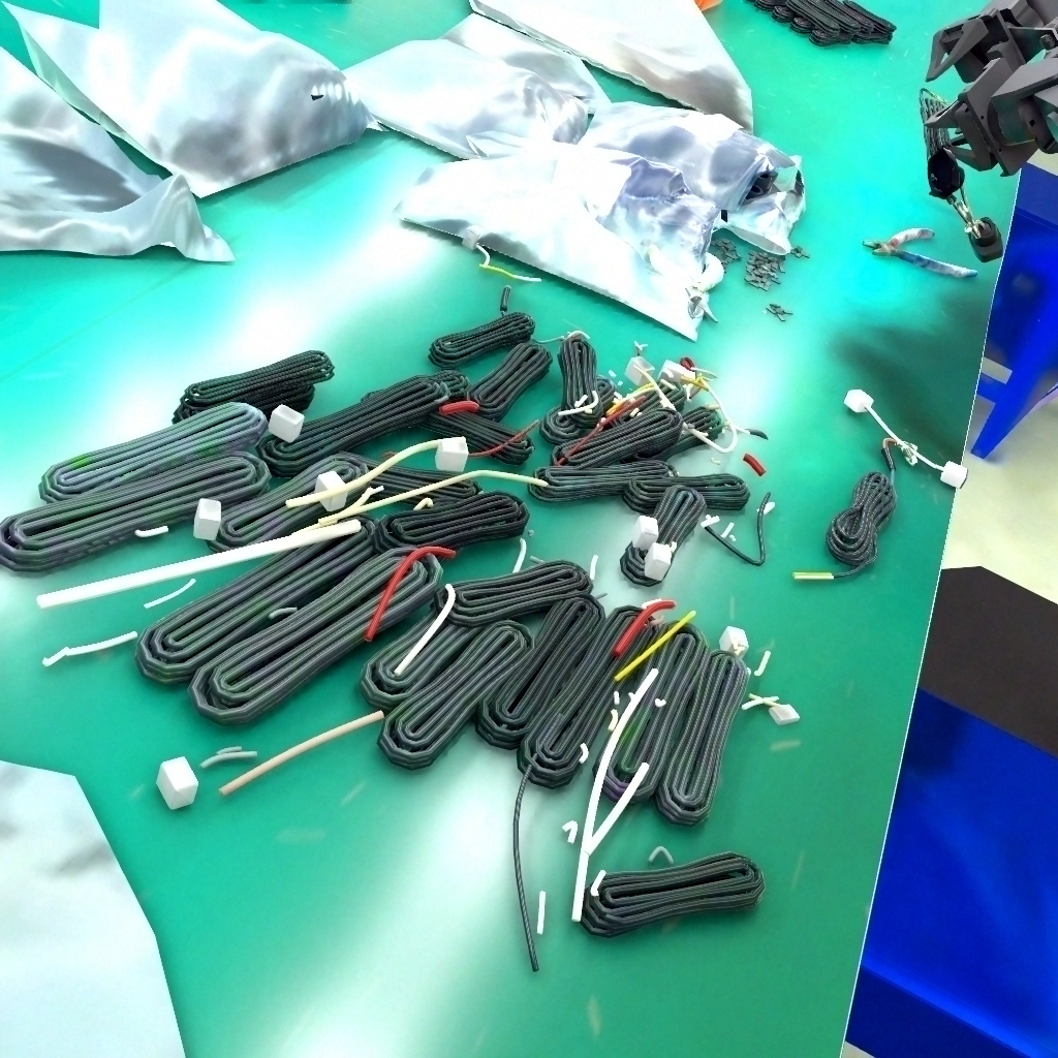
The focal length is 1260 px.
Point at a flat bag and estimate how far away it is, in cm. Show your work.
Location: (580, 194)
Edge pixels: (460, 161), (704, 262)
Span in the image = sqrt((704 - 460)**2 + (262 - 161)**2) = 264 px
True span ~ 27.2 cm
Depth = focal length * true span / span in the image = 1260 * 27.2 / 264 = 129.8 cm
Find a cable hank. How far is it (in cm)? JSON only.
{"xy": [716, 719], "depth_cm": 79.5}
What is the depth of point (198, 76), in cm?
116.7
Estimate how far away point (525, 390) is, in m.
1.035
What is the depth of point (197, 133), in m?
1.143
